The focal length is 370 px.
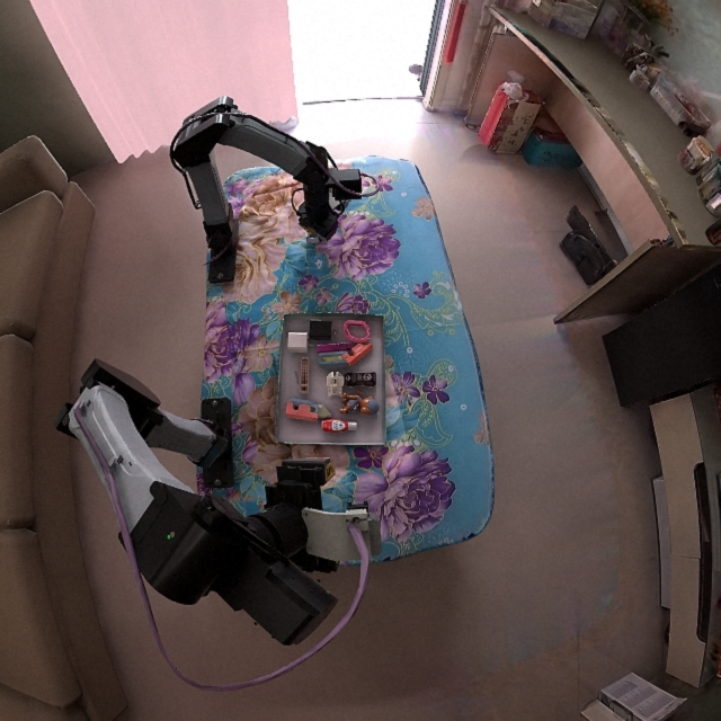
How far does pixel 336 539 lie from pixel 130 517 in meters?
0.198

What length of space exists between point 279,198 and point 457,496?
910mm

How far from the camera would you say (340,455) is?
77.4 centimetres

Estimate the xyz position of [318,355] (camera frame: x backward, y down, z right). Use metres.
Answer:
(-0.835, -0.012, -0.097)

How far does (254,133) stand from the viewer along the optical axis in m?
0.541

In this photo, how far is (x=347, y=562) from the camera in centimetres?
70.0

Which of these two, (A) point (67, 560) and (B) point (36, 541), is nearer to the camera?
(B) point (36, 541)

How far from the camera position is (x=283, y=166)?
0.627 m

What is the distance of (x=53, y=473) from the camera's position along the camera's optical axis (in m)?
0.935

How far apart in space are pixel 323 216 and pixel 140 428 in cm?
61.4

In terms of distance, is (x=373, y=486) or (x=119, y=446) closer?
(x=119, y=446)

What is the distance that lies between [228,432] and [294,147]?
60.3cm

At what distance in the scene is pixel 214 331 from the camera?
2.761 feet

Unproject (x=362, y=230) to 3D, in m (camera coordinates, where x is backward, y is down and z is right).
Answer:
(-0.946, -0.352, 0.005)

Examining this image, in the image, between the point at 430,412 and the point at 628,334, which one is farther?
the point at 628,334

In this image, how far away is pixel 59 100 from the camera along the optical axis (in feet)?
3.404

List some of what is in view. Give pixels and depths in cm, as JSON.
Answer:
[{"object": "shallow open box", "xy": [306, 430], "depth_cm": 78.4}]

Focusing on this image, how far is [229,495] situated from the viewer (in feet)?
2.398
